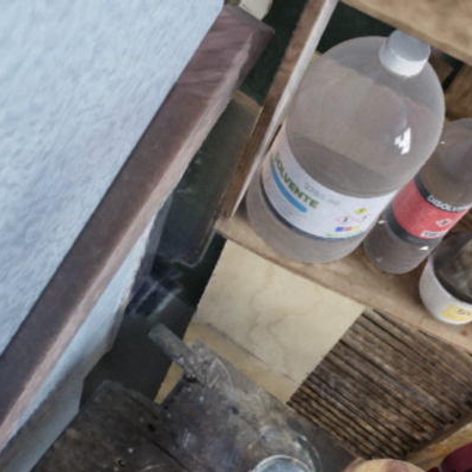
How wide is the large clear bottle seen at x=322, y=213?
Answer: 13.9 cm
How far into the scene is the large clear bottle seen at x=322, y=213, counting from the camera?
Answer: 87.0 cm
From the camera, how far is the sandpaper sheets seen at x=461, y=282?
Answer: 93.4 cm
